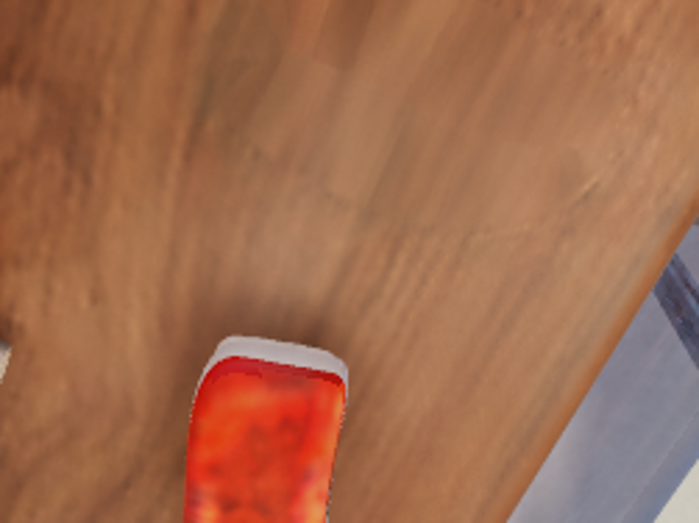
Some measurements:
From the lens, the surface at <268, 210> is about 7.4 inches away.
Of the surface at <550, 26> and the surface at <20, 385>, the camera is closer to the surface at <550, 26>.
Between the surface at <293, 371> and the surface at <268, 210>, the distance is 1.2 inches.
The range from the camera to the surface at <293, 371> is 7.2 inches.
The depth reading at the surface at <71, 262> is 7.6 inches.
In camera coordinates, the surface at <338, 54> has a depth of 6.8 inches.
